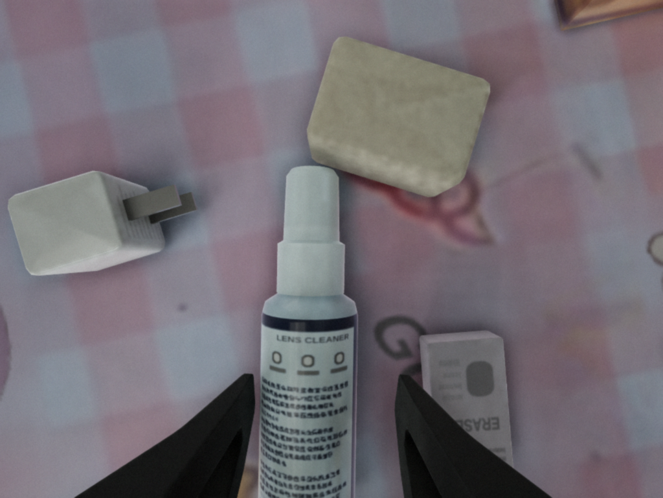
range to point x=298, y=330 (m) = 0.095
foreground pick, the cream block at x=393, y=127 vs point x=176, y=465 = point x=176, y=465
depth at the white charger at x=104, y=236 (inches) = 3.9
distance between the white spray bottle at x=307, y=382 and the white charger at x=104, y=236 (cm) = 7.0
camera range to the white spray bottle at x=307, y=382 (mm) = 95
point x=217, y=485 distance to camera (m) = 0.088
